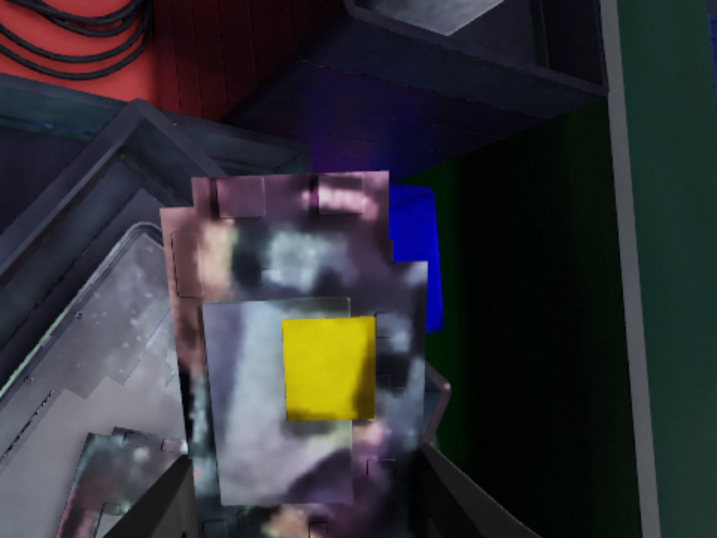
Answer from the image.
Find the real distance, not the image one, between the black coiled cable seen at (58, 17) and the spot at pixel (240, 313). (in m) Around 0.392 metres, point to point.
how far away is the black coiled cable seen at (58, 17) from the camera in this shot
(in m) Roughly 0.375 metres.
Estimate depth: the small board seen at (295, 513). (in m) The depth is 0.105 metres.
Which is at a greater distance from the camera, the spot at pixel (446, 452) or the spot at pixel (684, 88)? Farther: the spot at pixel (684, 88)
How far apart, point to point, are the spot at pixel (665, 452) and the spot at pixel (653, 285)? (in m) About 0.270 metres, straight-line.
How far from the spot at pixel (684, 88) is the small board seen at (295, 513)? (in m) They're about 1.237 metres apart.
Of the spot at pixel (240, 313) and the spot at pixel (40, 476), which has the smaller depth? Looks like the spot at pixel (240, 313).
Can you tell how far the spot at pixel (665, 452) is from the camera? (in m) Close to 0.869 metres.
